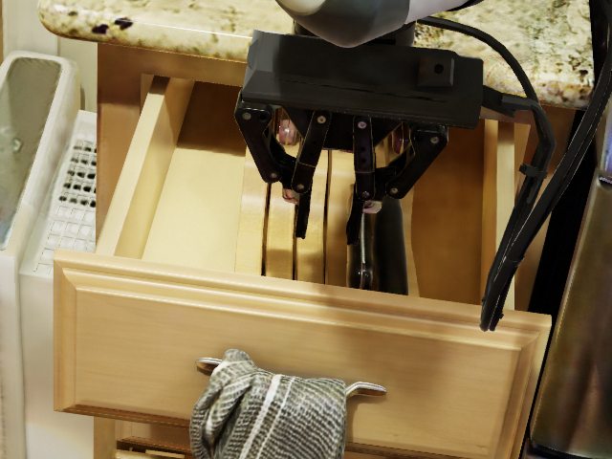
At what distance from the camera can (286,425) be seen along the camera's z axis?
103.1 cm

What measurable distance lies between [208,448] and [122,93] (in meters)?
0.337

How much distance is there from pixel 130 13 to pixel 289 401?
33.4 centimetres

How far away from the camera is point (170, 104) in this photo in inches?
50.30

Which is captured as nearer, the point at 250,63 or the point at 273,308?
the point at 250,63

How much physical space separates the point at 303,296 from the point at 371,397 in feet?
0.302

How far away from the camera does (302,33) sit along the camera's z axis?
93.8 centimetres

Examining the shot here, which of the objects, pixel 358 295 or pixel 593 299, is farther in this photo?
pixel 593 299

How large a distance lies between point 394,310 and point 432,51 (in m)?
0.207

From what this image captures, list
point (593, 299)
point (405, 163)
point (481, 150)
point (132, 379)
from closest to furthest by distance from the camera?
1. point (405, 163)
2. point (132, 379)
3. point (593, 299)
4. point (481, 150)

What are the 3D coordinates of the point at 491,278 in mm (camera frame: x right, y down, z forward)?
(108, 29, 922)

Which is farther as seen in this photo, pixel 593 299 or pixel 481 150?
pixel 481 150

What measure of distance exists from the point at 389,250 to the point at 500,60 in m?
0.169

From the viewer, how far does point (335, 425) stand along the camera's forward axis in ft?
3.382

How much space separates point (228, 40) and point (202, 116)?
191mm

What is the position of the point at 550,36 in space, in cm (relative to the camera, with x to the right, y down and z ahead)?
(18.7, -14.7, 121.0)

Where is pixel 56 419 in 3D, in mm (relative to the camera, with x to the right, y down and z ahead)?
(-282, 215, 1790)

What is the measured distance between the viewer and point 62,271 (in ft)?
3.377

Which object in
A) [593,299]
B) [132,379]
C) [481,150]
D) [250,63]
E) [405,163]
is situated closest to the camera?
[250,63]

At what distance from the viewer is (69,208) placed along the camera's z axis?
5.771ft

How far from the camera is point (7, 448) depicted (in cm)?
182.3

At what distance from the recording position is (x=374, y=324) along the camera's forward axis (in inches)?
40.39

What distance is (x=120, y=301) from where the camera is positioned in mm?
1033
